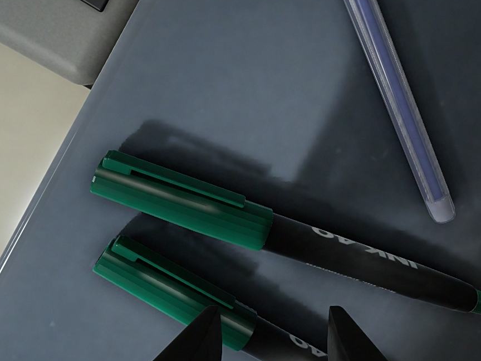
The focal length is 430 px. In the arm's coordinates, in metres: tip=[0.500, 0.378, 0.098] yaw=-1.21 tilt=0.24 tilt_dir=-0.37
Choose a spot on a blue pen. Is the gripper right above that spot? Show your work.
Blue pen: pixel (421, 151)
Where the gripper would land: (259, 263)
Offset right in the picture ≈ 0.051 m
Offset up in the picture ≈ 0.039 m
Picture right, in the arm's axes = (cos(yaw), sin(yaw)) = (cos(-1.21), sin(-1.21)) = (0.353, -0.936)
Picture up, in the arm's axes = (-sin(yaw), cos(yaw)) = (0.936, 0.353)
Move = offset right × picture right + offset up × picture up = 0.051 × (0.353, -0.936) + 0.039 × (0.936, 0.353) = (0.055, -0.034) m
Goal = tip + move = (0.500, 0.378) + (0.055, -0.034) = (0.555, 0.344) m
Distance to move = √(0.055² + (-0.034)²) = 0.065 m
Lined up (within 0.02 m)? 0.065 ≥ 0.02, so no
